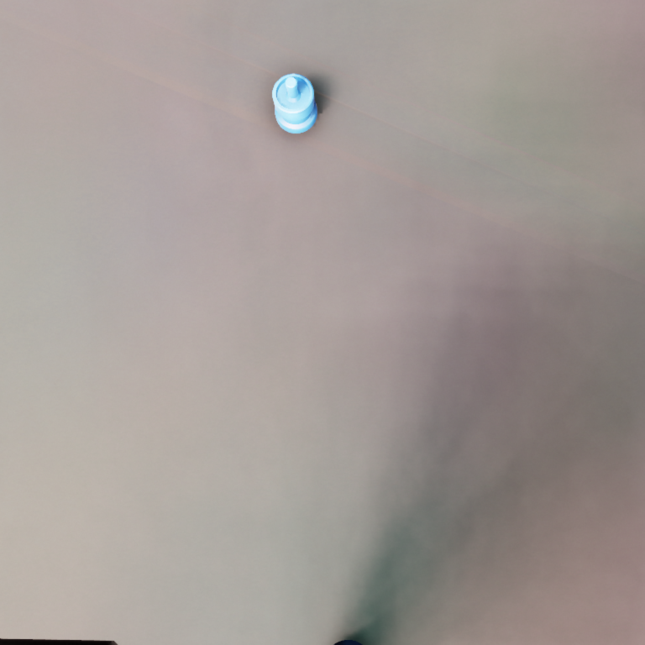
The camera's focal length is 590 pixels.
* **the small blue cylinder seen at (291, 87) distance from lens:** 17.9cm
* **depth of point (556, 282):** 19.3cm
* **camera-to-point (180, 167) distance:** 19.9cm
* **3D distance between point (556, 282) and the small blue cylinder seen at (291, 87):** 10.5cm
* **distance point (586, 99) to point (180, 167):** 13.9cm
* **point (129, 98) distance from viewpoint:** 20.2cm
